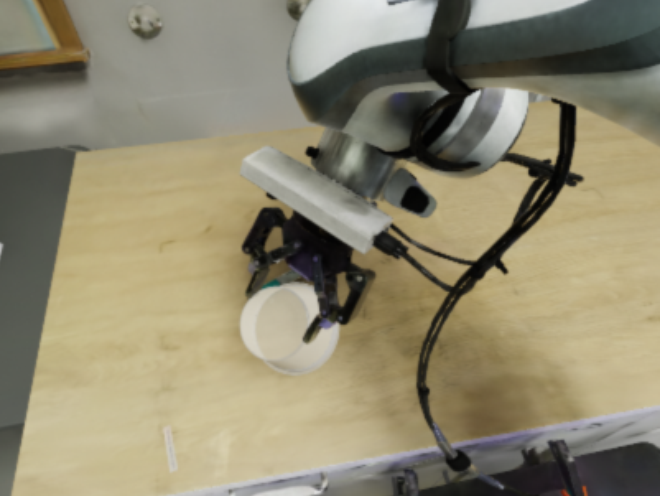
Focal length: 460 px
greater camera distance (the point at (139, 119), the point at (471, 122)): The point at (139, 119).
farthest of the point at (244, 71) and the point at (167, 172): The point at (244, 71).
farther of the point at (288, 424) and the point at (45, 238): The point at (45, 238).
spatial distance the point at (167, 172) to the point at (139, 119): 18.9 inches.
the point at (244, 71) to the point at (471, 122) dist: 40.1 inches.
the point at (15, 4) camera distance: 38.0 inches.
